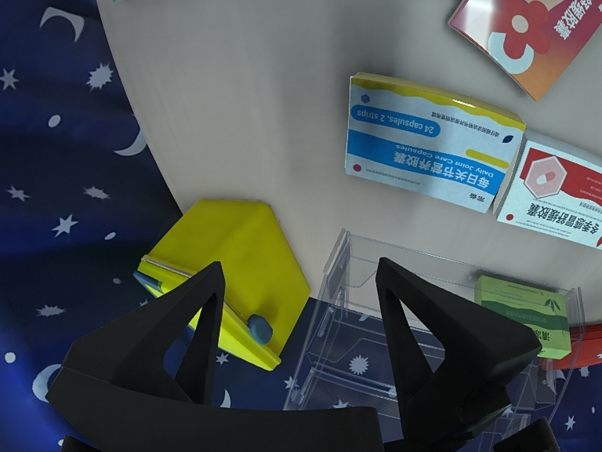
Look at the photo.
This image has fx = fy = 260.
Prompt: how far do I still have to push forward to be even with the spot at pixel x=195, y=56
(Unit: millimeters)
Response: 172 mm

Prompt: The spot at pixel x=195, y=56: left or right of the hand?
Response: left

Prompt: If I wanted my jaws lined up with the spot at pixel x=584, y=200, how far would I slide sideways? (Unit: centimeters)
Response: right by 21.7 cm

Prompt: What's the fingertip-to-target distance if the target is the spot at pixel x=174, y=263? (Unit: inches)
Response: 8.4 in

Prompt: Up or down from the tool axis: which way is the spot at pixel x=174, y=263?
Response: down

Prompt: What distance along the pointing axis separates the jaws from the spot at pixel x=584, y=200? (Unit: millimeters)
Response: 12 mm

